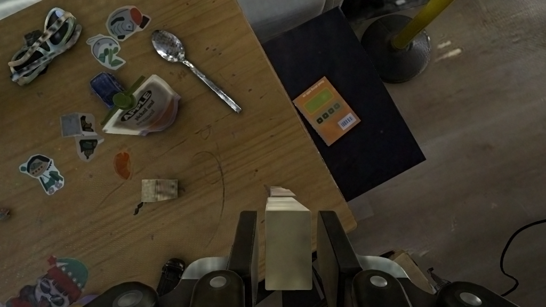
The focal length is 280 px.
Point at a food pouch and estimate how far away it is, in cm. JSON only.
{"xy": [151, 112], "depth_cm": 32.9}
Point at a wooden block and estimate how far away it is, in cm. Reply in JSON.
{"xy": [152, 195], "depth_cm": 31.4}
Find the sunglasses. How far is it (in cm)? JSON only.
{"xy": [54, 38], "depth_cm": 39.6}
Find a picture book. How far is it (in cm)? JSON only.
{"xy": [321, 109], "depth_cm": 93.8}
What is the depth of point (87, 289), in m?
0.377
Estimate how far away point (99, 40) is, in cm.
40.8
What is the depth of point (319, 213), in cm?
10.9
